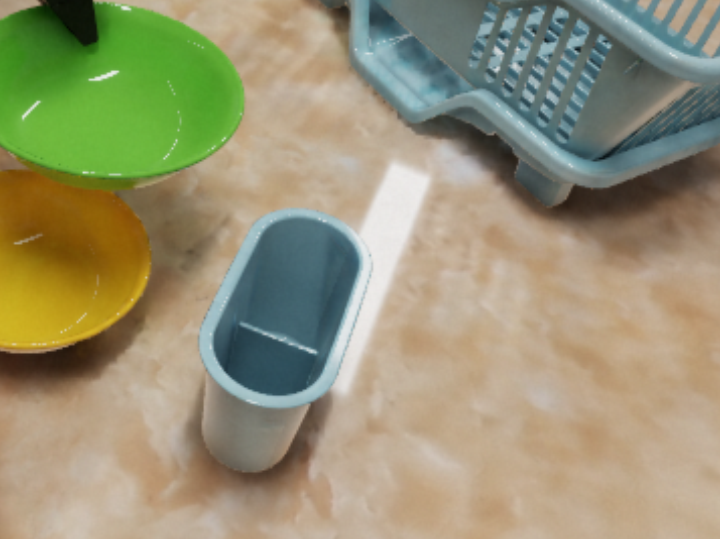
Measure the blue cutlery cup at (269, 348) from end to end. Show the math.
Actual size ≈ 15.4 cm
Endpoints: (215, 457), (335, 218)
Apparent size = √((335 − 215)² + (457 − 218)²) = 267 px
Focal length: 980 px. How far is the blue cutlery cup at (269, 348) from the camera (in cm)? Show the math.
Depth = focal length × actual size / apparent size = 980 × 15.4 / 267 = 56.5 cm
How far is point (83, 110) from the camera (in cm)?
63.9
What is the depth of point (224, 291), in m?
0.536
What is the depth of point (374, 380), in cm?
63.0
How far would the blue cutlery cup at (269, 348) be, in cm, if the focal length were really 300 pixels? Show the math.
Depth = focal length × actual size / apparent size = 300 × 15.4 / 267 = 17.3 cm
